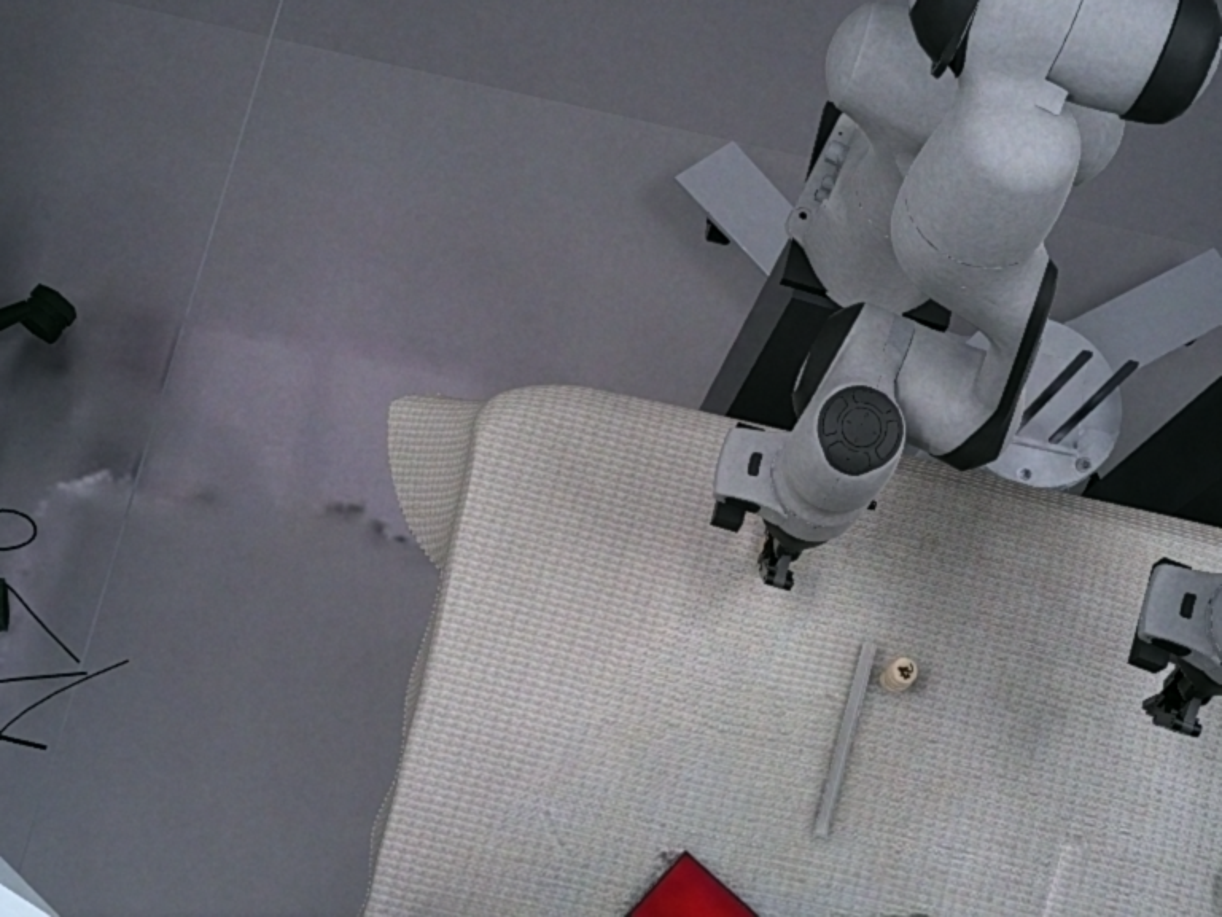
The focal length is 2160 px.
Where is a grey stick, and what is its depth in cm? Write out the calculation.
Pixel: (855, 710)
Edge pixels: (819, 835), (870, 643)
Size in the image = sqrt((870 - 819)^2 + (835 - 643)^2) = 199 px
Physical size ≈ 18.6 cm
Distance = focal length * physical size / size in the image = 2160 * 18.6 / 199 = 201.9 cm
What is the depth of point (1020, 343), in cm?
164.8
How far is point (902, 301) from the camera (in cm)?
210.3
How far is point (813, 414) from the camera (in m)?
1.715
